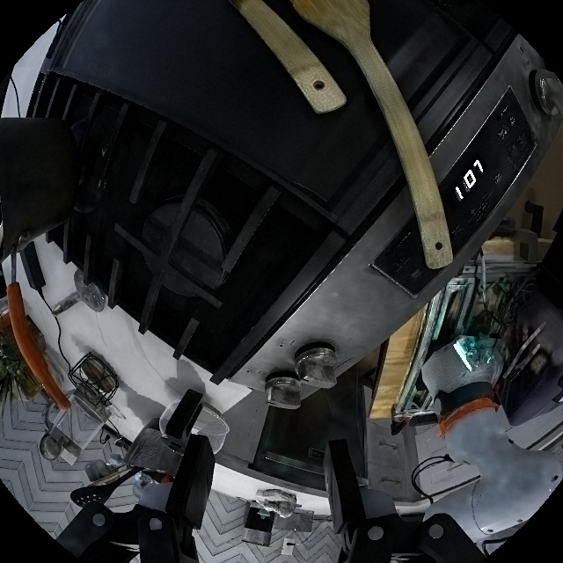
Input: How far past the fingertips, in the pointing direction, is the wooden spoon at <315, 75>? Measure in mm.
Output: about 96 mm
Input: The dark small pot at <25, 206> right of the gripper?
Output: no
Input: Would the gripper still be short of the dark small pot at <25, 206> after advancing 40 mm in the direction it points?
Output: yes
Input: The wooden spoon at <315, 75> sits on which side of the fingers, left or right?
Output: right
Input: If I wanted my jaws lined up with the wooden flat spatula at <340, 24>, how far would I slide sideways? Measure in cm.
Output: right by 5.0 cm
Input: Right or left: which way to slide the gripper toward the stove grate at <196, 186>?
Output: left
